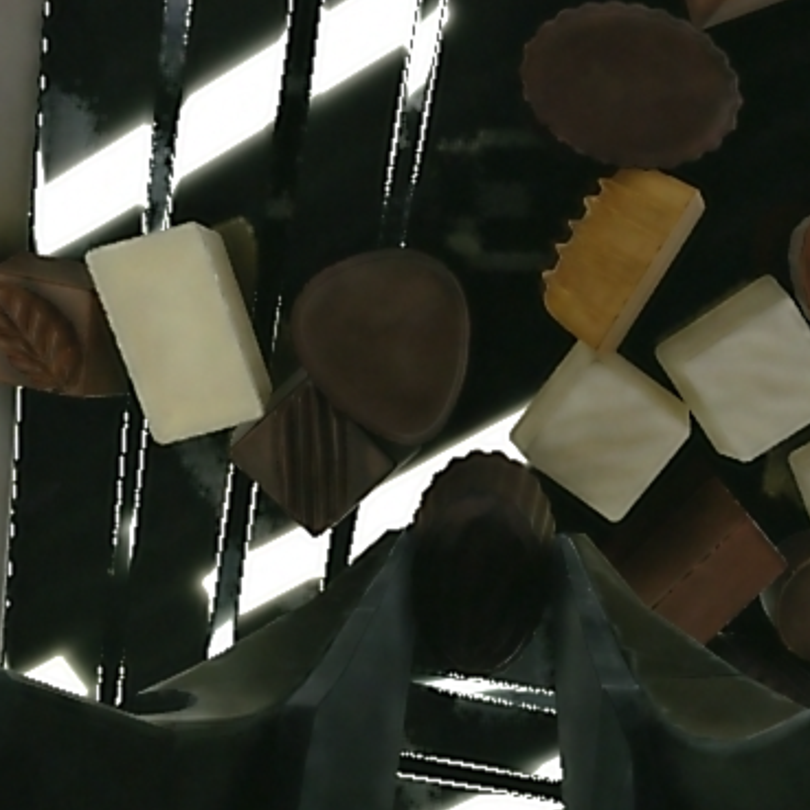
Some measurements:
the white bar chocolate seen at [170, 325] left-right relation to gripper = left
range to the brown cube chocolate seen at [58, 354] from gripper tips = 81 mm
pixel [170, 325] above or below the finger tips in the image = above
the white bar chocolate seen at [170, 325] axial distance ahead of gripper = 35 mm
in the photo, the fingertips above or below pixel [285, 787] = above
